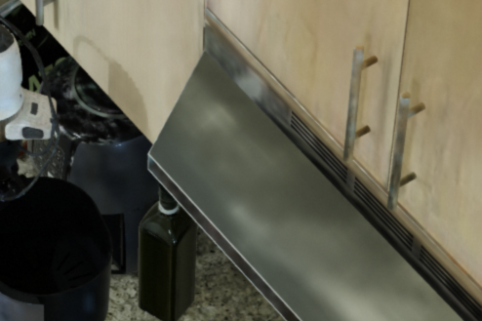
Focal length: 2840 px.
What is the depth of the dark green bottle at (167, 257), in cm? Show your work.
Real size ≈ 9.4 cm
Edge pixels: (138, 257), (195, 258)
Apparent size = sqrt((195 - 138)^2 + (258 - 257)^2) = 57 px
Distance = focal length * real size / apparent size = 2840 * 9.4 / 57 = 468.4 cm
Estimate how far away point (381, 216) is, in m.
3.54
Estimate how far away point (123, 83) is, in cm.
406.5
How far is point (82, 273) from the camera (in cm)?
419.9
